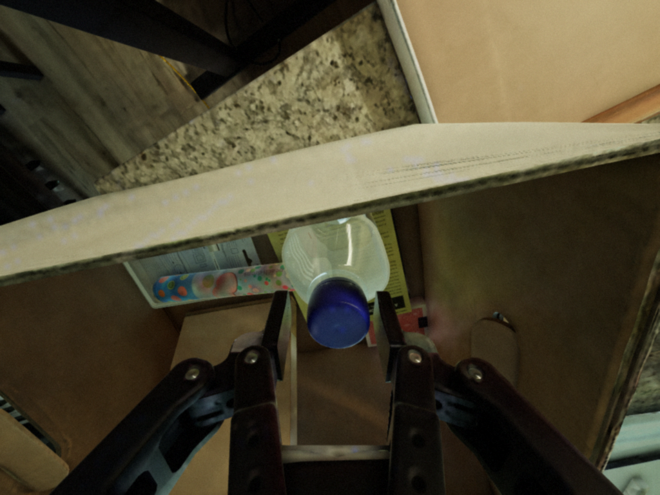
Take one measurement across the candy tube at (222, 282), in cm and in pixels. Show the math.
Actual span ~ 3.2 cm
Opposite edges: (222, 270), (224, 297)
Span in the image = sqrt((224 - 222)**2 + (297 - 270)**2) = 27 px
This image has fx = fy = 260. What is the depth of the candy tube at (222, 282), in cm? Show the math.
Depth = focal length * actual span / span in the image = 260 * 3.2 / 27 = 30.8 cm
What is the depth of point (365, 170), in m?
0.09
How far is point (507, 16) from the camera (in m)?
0.24
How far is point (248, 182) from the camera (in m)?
0.13
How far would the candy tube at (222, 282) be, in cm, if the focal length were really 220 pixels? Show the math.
Depth = focal length * actual span / span in the image = 220 * 3.2 / 27 = 26.1 cm
